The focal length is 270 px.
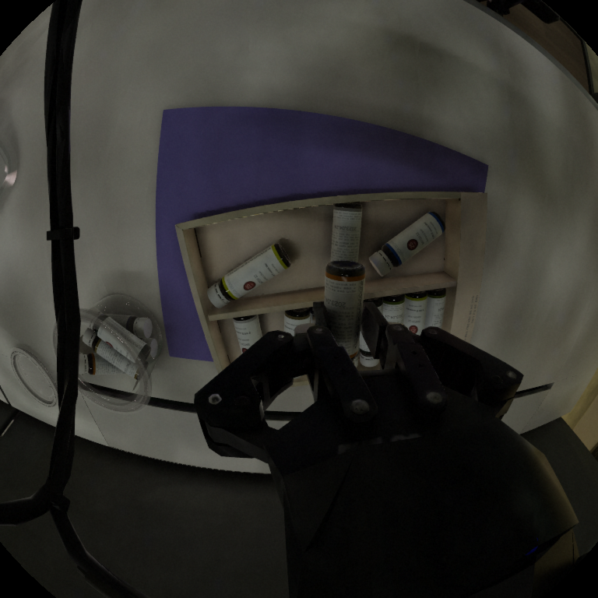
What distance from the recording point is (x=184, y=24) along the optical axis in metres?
0.137

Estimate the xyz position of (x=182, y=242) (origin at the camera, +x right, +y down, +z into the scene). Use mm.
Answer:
(-96, -46, 201)

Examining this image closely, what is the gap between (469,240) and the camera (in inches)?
8.42

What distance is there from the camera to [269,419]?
1.081 ft

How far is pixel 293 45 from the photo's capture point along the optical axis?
0.160m

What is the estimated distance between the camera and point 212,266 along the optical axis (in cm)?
23.7

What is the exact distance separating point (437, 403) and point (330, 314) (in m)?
0.092

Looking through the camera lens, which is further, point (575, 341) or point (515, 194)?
point (575, 341)

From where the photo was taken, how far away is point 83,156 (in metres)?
0.180

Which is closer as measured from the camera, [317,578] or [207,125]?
[317,578]

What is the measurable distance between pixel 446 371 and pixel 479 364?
0.085 feet

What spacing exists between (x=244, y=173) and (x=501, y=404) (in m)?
0.236

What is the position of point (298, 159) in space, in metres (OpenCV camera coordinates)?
(0.000, -0.119, 0.206)

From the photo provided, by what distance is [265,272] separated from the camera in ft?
0.718

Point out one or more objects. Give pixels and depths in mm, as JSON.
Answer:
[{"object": "round lid", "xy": [29, 371], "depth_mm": 280}, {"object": "white vial", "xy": [399, 255], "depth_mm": 219}]

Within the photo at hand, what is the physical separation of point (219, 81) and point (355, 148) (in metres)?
0.137

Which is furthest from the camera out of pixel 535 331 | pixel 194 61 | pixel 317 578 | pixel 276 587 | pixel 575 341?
pixel 575 341

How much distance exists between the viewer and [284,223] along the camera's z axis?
227 mm
